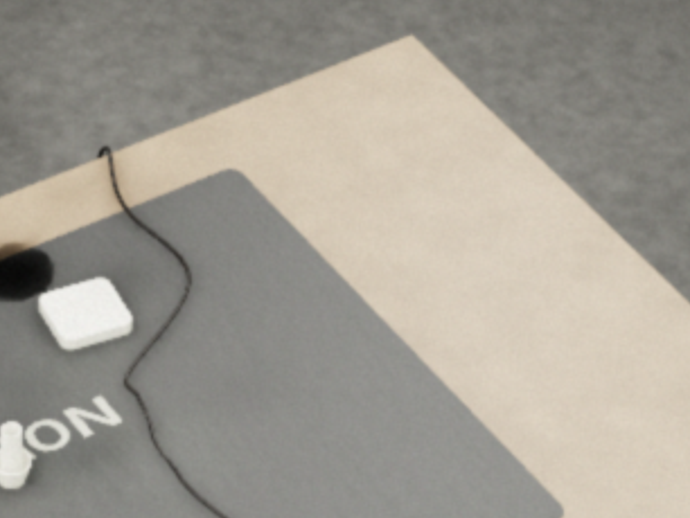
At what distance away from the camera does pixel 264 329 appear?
415.3cm

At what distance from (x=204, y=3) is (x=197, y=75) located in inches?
5.73

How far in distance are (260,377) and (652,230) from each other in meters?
1.394

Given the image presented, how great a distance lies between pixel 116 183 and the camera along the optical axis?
14.064ft

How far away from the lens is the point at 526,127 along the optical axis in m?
5.544

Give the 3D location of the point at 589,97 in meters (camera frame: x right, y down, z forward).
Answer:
(0.313, -0.206, 5.593)

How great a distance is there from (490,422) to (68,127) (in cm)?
152.6

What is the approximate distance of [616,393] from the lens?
13.516 feet

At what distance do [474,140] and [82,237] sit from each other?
421 mm

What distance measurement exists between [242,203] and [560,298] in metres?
0.329

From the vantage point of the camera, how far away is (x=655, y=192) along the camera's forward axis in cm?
546.6

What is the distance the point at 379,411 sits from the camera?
408.1 centimetres

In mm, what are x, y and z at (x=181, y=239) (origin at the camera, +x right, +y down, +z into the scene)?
(-158, -19, 4240)

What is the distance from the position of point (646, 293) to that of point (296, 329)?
345 mm

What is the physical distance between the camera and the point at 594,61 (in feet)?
18.526

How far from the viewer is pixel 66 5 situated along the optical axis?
5670 millimetres

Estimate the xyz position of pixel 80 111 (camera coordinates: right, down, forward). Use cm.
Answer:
(-33.4, -18.6, 551.7)

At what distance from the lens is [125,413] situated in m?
4.060
